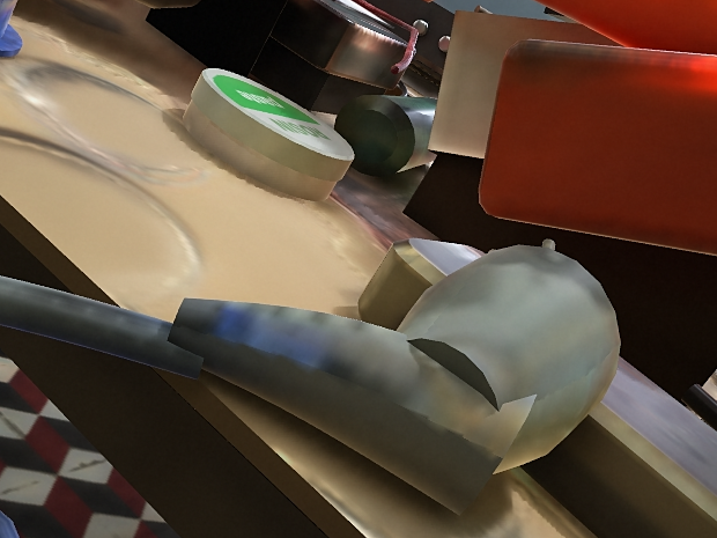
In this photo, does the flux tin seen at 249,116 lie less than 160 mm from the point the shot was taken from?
no

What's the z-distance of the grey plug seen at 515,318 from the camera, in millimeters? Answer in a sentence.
Its depth is about 157 mm.

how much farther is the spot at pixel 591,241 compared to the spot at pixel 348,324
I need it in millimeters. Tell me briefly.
176 mm more distance.

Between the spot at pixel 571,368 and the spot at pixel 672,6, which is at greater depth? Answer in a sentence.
The spot at pixel 672,6 is the farther one.

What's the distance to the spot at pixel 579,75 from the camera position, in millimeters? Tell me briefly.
260 mm or so.

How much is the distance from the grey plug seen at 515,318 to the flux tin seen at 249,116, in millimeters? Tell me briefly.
Best guess: 150 mm.

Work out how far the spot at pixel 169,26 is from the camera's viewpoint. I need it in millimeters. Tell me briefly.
Approximately 414 mm.

